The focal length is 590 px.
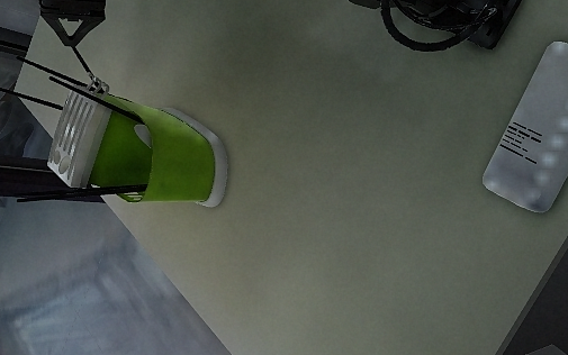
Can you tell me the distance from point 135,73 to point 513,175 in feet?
2.42

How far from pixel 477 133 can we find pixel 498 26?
115 millimetres

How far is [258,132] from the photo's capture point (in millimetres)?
860

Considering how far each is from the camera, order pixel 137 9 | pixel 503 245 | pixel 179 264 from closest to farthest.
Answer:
pixel 503 245, pixel 179 264, pixel 137 9

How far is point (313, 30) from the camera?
806 mm

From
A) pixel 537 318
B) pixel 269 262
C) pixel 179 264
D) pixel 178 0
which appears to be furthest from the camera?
pixel 537 318

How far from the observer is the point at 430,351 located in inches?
25.34

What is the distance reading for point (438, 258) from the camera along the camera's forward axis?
2.124 ft

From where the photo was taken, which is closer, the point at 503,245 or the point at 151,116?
the point at 503,245

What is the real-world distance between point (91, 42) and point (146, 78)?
0.22 m

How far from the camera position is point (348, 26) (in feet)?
2.51

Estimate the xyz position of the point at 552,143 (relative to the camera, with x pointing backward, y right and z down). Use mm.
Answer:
(-545, 256, -33)

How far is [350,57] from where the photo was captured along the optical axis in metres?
0.76

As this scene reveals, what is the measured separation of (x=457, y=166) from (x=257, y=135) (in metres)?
0.32

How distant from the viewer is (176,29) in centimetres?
101.8

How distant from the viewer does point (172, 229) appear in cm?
97.2

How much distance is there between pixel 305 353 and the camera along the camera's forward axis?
0.76 metres

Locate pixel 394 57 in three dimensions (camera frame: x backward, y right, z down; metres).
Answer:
(-0.712, 0.134, -0.146)

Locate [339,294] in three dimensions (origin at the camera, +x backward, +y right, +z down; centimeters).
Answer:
(-73.5, 6.9, 14.6)

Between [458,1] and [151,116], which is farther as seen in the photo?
[151,116]

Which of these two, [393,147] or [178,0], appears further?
[178,0]

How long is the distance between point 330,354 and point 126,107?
0.43 meters

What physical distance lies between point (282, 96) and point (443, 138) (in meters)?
0.26
